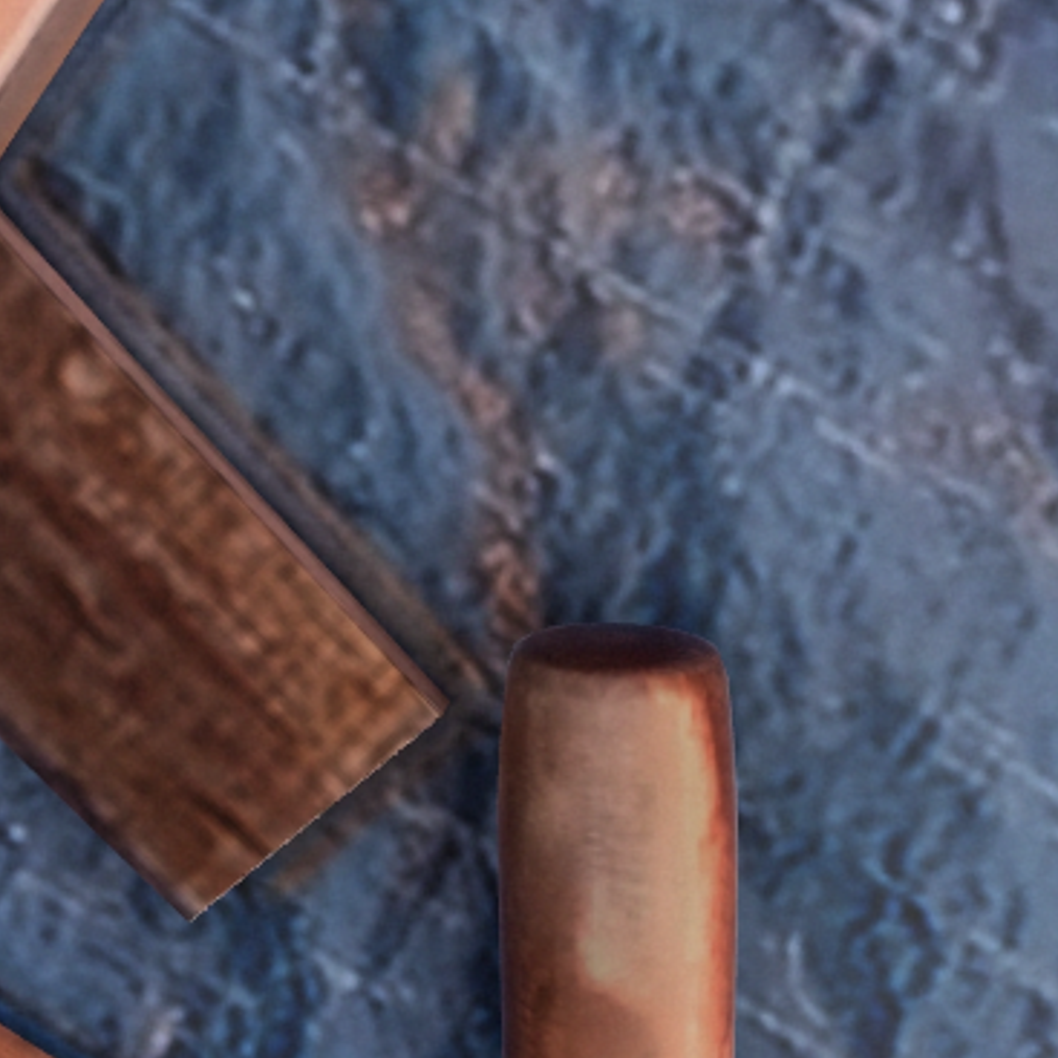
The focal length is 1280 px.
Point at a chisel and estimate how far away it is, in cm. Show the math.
Pixel: (655, 1033)
Opposite edges: (502, 987), (734, 987)
Size in the image = 734 - 502 = 232 px
Real size ≈ 3.1 cm
Distance from the camera = focal length * real size / size in the image = 1280 * 3.1 / 232 = 17.1 cm
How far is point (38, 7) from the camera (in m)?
0.172
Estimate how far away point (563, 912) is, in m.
0.164
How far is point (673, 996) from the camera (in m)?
0.166
